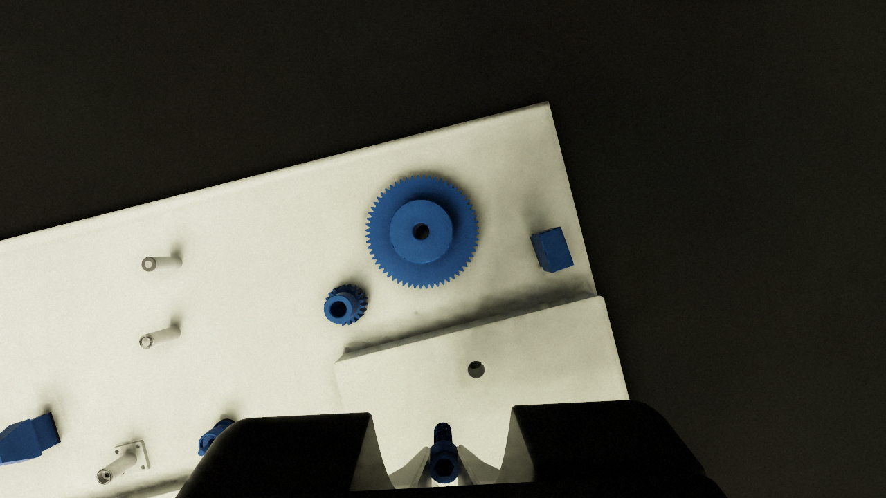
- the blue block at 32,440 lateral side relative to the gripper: Left.
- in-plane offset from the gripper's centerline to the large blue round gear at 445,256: 0.2 in right, 2.4 in up.
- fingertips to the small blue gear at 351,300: 1.8 in left, 1.6 in up, 2.2 in forward.
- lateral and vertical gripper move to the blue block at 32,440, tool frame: 8.7 in left, 1.2 in down.
